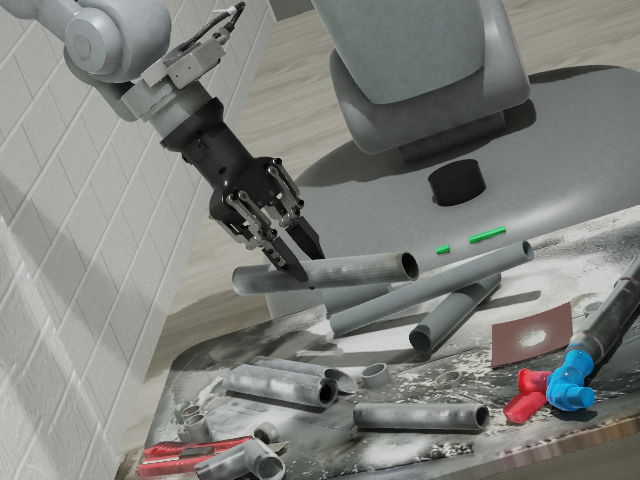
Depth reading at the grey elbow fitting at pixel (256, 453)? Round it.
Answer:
178 cm
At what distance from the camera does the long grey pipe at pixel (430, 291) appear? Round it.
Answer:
196 cm
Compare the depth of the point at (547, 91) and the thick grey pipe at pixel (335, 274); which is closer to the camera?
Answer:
The thick grey pipe at pixel (335, 274)
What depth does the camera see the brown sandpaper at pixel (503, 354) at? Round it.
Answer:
184 cm
